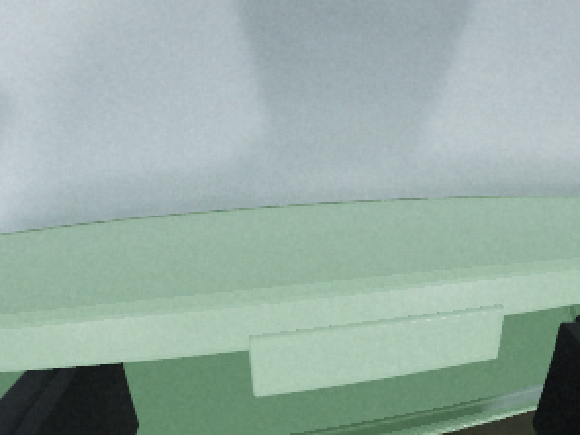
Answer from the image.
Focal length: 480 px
Say the depth of the green plastic box seen at x=326, y=359. Measure in meters.
Answer: 0.062
Depth of the spot at pixel x=559, y=381 from the viewer (meters)?
Answer: 0.066
Could you check if the spot at pixel x=563, y=406 is closer to the camera than 0.05 metres? Answer yes or no.
Answer: no
what is distance of the spot at pixel x=8, y=408 to the camera
Measure in meters.
Answer: 0.049
How far is the spot at pixel x=555, y=424 from me, looking through this camera (meters)?
Answer: 0.065
